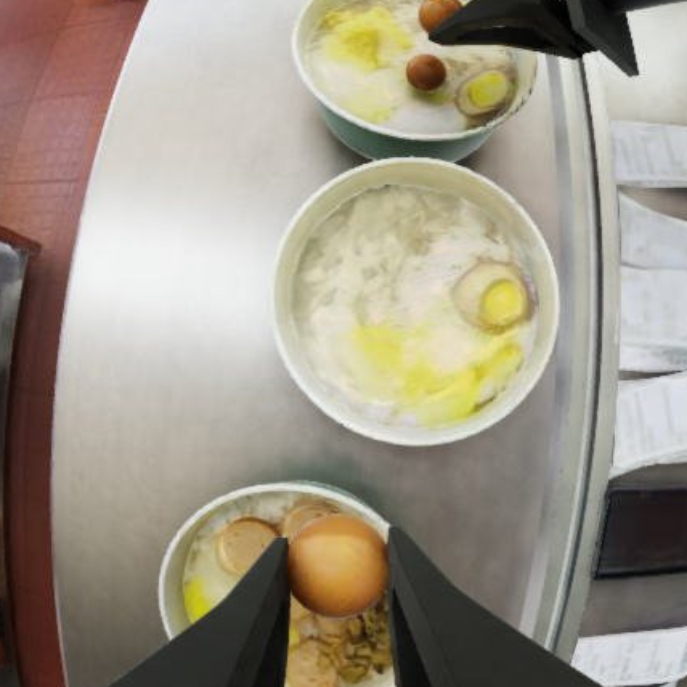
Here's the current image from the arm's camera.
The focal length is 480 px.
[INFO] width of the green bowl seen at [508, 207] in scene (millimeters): 165
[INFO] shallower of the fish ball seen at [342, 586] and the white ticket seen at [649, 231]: fish ball
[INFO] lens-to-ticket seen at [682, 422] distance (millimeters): 291
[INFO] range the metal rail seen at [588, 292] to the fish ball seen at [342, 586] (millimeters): 282
